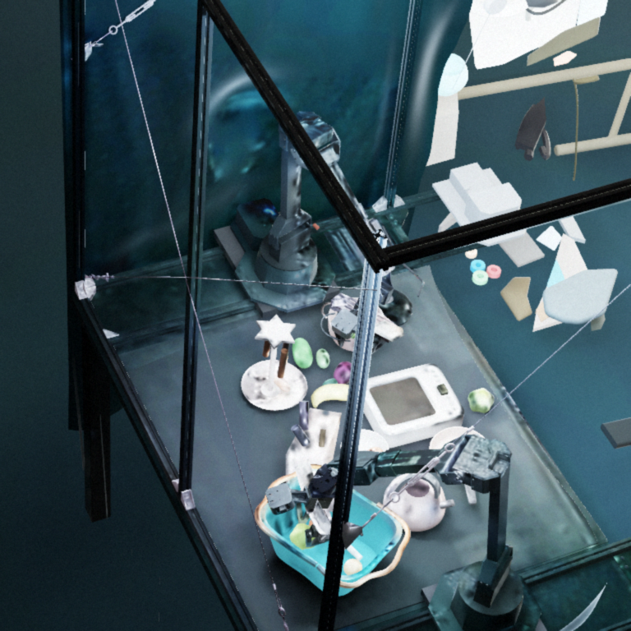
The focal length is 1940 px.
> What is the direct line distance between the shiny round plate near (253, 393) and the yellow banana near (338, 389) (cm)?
18 cm
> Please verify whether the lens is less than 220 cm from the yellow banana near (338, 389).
no
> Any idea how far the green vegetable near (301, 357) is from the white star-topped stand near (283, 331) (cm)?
19 cm
